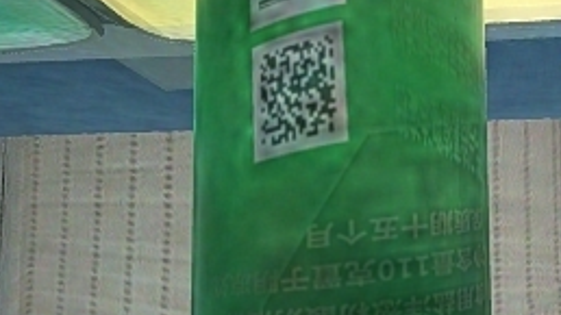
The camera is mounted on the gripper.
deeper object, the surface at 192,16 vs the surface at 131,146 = surface at 131,146
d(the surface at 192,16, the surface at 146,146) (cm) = 53.1
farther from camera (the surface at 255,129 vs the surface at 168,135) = surface at 168,135
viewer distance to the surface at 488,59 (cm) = 32.9
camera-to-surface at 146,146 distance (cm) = 78.6
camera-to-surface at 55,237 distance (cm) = 89.2
